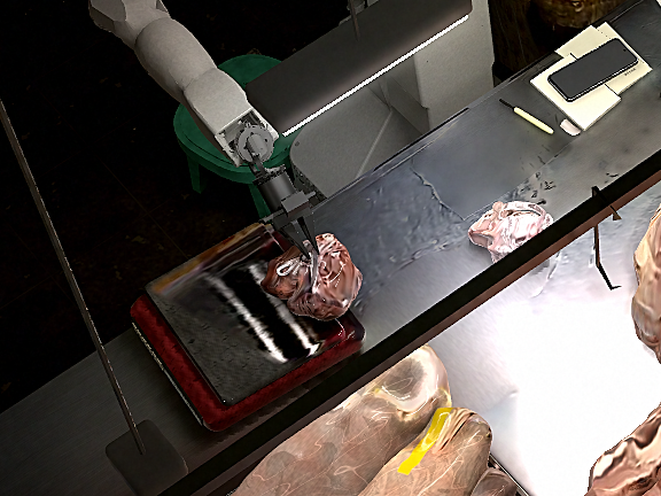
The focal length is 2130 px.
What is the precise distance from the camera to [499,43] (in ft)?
14.756

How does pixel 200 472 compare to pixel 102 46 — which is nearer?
pixel 200 472

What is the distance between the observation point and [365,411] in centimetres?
355.7

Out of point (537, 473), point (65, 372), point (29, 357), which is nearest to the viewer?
point (537, 473)

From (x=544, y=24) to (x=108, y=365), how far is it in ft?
6.884

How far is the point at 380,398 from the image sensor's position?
141.09 inches

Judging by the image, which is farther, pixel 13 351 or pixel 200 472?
pixel 13 351

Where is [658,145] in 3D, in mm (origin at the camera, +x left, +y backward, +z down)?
(-613, -3980, -192)

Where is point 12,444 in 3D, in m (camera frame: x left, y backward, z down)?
(0.565, -3.791, 0.349)

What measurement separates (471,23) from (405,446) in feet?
3.155

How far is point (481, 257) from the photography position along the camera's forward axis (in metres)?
3.886

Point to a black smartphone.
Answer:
[596, 75]

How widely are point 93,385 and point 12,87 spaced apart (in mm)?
1715

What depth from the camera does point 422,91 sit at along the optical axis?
419.0cm

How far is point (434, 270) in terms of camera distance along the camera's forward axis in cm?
388.4

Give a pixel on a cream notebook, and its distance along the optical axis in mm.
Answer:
[597, 102], 4049 mm

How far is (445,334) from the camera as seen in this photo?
3.798 metres

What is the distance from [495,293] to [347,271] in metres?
1.531

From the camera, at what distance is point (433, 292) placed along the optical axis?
3.856m
